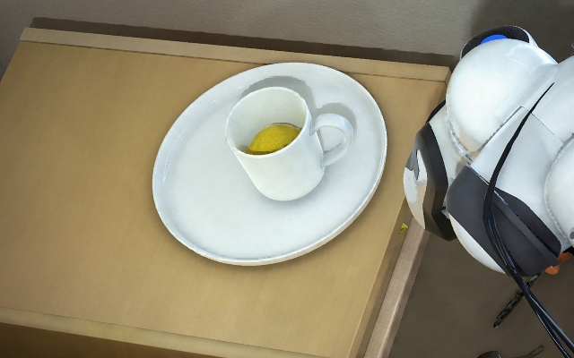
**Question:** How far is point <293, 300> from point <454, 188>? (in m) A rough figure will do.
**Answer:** 0.6 meters.

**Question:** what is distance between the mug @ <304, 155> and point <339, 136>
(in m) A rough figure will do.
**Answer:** 0.1 meters.

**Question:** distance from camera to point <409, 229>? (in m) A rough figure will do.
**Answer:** 2.3 meters.

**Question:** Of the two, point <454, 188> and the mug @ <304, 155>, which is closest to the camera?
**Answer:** Point <454, 188>.

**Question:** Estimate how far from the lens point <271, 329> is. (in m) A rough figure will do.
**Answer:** 2.2 meters.

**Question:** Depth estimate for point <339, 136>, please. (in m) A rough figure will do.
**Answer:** 2.4 meters.

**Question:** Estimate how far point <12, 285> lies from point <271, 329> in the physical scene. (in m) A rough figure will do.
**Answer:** 0.3 meters.

